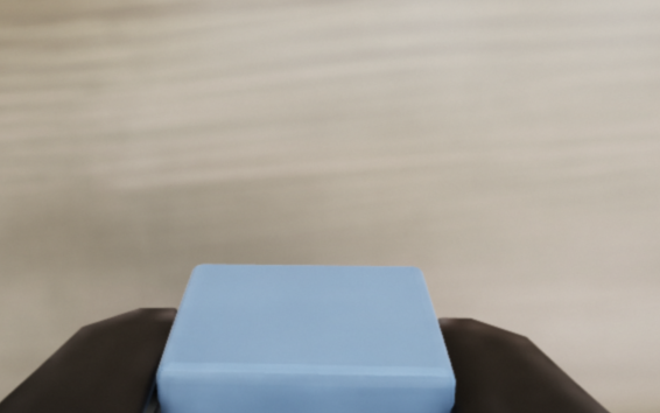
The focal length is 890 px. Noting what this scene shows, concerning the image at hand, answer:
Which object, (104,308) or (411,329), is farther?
(104,308)

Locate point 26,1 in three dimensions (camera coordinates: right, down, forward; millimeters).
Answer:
(-50, -34, 146)

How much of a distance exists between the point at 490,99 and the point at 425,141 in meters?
0.013

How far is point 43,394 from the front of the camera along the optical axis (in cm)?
8.7

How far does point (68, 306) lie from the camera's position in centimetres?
16.3

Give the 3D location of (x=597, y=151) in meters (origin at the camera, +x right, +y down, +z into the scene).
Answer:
(0.046, -0.010, 0.155)

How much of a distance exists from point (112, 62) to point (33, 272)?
42mm

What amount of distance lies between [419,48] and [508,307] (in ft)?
0.166

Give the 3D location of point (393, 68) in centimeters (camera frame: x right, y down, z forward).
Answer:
(1.1, -2.3, 15.0)

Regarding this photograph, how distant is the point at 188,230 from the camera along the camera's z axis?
159mm

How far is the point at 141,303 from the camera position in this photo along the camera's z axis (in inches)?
6.41

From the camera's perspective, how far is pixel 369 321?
0.097 m

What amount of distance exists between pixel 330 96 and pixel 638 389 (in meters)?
0.081

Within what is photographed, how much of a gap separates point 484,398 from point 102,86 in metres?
0.091

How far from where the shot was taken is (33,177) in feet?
0.509

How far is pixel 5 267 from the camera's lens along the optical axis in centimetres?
16.0

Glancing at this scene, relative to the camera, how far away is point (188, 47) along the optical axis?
148 mm

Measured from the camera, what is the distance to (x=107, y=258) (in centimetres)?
16.0

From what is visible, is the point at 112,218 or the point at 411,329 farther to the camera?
the point at 112,218

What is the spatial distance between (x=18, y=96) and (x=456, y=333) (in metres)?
0.089

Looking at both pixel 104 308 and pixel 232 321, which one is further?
pixel 104 308
